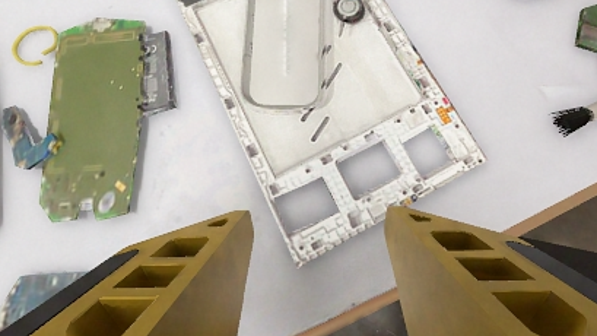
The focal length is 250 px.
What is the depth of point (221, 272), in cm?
6.7
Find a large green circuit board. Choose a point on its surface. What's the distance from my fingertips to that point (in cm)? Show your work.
Where the fingertips would meet: at (318, 221), depth ≈ 9.5 cm
Large green circuit board: at (83, 107), depth ≈ 15.2 cm
Ahead = object depth − fingertip depth = 15.2 − 9.5 = 5.7 cm
Right of the fingertips ≈ -13.9 cm
Down from the fingertips ≈ -5.1 cm
Distance = √(ahead² + right² + down²) = √(5.7² + (-13.9)² + (-5.1)²) = 15.9 cm
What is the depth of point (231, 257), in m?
0.074
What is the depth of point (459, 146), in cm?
14.8
